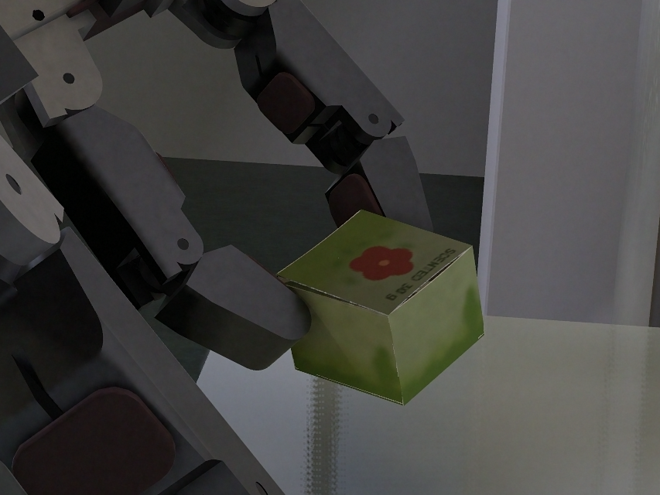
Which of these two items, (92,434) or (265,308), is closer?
(92,434)

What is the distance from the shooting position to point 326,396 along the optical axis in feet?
3.036

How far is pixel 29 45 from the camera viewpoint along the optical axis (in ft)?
2.440

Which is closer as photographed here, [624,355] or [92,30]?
[92,30]

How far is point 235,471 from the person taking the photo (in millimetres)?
379

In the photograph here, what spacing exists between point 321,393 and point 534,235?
1244 mm

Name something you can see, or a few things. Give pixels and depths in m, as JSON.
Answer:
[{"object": "small green cardboard box", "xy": [360, 278], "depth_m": 0.750}]

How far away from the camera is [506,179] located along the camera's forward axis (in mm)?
2135

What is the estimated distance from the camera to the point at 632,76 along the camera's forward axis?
210.1 cm

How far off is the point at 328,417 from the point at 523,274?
1.285 m

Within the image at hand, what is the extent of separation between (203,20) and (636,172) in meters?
1.267

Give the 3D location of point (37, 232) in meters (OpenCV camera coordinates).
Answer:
(-0.056, -0.003, 0.363)

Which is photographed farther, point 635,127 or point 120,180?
point 635,127

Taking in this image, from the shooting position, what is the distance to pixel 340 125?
82.0cm

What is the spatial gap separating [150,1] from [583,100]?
134.4 cm

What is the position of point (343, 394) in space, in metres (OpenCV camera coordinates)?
(0.007, 0.072, 0.931)

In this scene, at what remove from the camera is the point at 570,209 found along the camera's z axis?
2.140 metres

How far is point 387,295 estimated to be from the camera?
0.737 m
